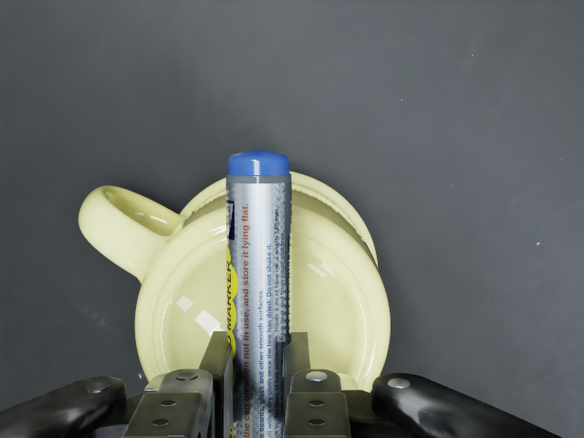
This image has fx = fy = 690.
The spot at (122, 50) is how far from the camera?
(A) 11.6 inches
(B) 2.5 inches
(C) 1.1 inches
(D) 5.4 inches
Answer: (A)
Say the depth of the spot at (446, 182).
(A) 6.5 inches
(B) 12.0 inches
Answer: (B)
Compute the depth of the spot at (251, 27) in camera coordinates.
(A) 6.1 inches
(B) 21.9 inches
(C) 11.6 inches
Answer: (C)
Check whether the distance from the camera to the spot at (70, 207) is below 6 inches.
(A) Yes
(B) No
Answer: (B)
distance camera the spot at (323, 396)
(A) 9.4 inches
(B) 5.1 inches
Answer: (B)
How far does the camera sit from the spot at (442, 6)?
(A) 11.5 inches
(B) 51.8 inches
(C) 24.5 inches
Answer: (A)
